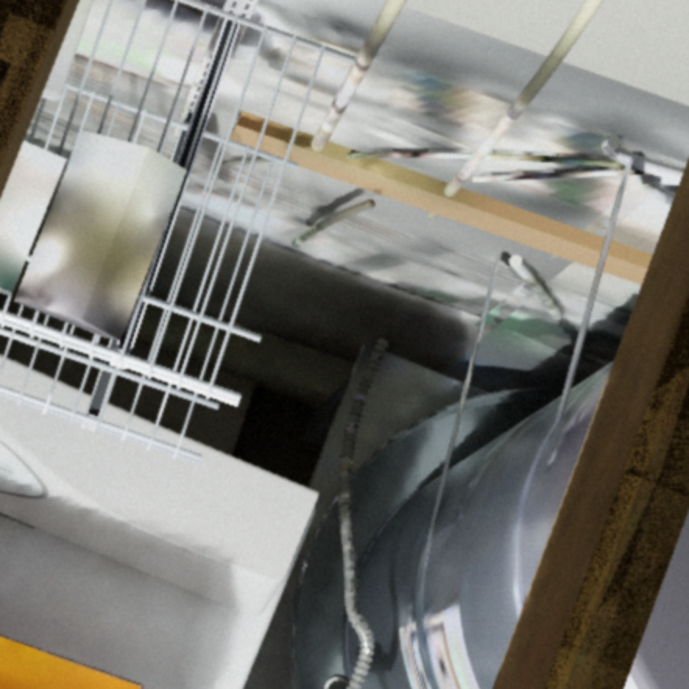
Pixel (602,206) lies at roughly 3.13 m from the camera.
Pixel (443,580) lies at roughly 3.22 m from the camera.
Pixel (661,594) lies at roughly 2.49 m from the camera.
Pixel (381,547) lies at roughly 3.78 m from the camera.
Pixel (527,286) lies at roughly 3.55 m from the camera.
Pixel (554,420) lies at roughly 2.92 m from the camera.
